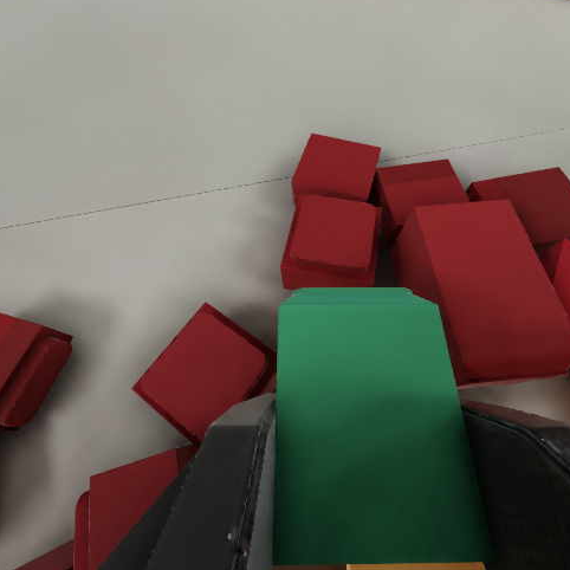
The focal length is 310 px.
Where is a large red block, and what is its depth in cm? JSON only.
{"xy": [440, 266], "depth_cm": 9.0}
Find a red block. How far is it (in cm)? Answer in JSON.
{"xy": [342, 256], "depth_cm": 10.1}
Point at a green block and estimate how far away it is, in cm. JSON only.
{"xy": [364, 408], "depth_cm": 5.2}
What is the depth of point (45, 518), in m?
0.09
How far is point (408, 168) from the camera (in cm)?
12.8
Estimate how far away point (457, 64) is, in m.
0.19
